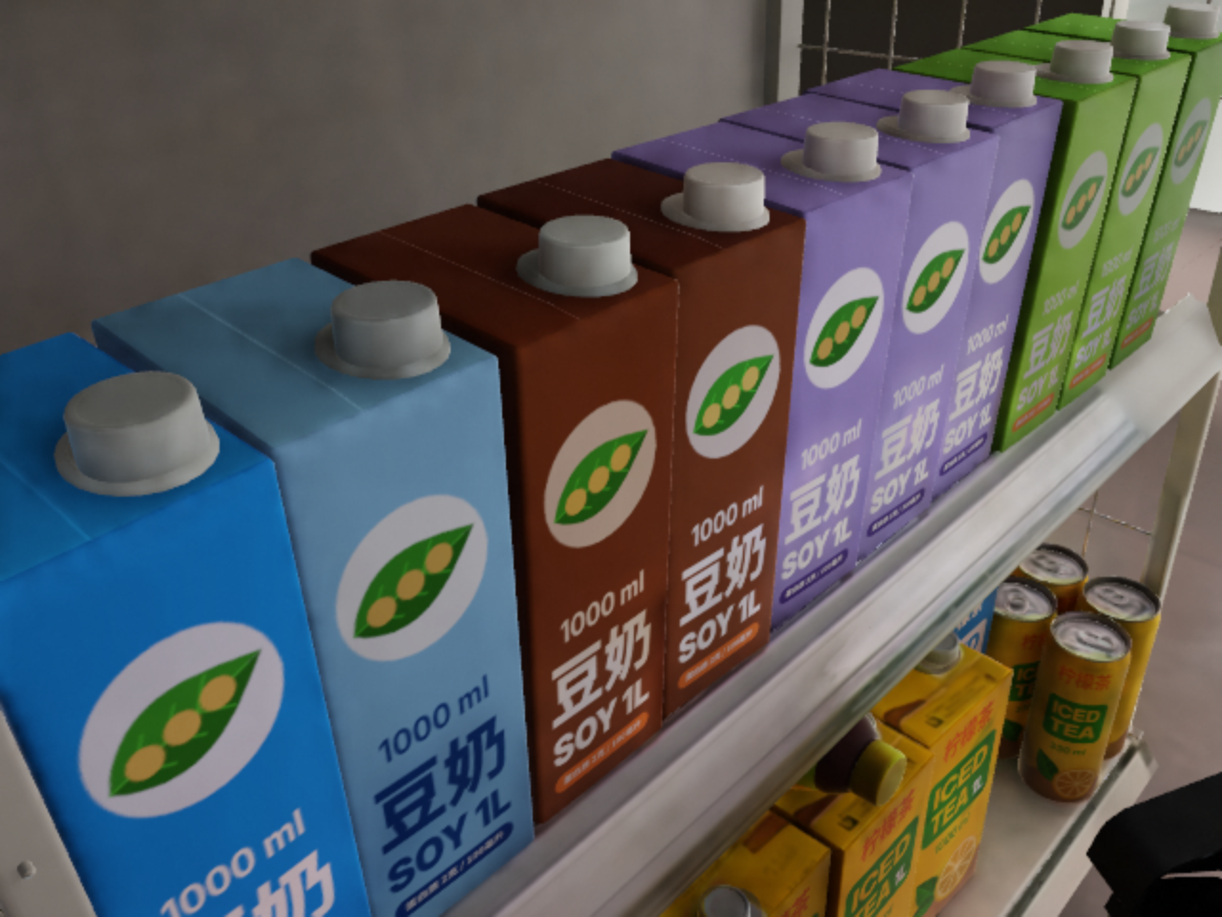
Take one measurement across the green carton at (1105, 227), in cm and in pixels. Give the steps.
Actual span ≈ 18.4 cm
Edge pixels: (1056, 408), (1152, 55)
Apparent span = sqrt((1152 - 1056)^2 + (408 - 55)^2) = 366 px
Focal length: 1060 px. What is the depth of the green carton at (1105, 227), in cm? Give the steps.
Depth = focal length * actual span / apparent span = 1060 * 18.4 / 366 = 53.3 cm
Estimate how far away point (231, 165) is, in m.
0.58
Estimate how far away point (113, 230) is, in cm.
55.1
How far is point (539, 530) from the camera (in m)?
0.30
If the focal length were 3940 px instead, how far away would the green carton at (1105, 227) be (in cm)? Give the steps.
Depth = focal length * actual span / apparent span = 3940 * 18.4 / 366 = 198.1 cm
